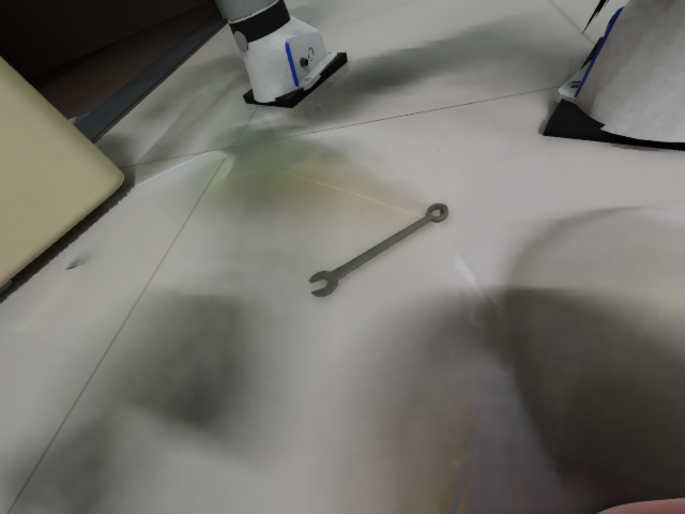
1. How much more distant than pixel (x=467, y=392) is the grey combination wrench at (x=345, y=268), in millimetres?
about 76 millimetres
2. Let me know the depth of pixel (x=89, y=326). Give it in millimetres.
about 310 millimetres
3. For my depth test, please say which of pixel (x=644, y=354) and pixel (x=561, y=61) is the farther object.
pixel (x=561, y=61)
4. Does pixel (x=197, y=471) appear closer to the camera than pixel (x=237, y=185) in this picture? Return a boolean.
true
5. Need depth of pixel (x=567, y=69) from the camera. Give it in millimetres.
about 399 millimetres
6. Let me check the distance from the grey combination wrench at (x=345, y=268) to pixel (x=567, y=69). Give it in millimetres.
about 435 millimetres
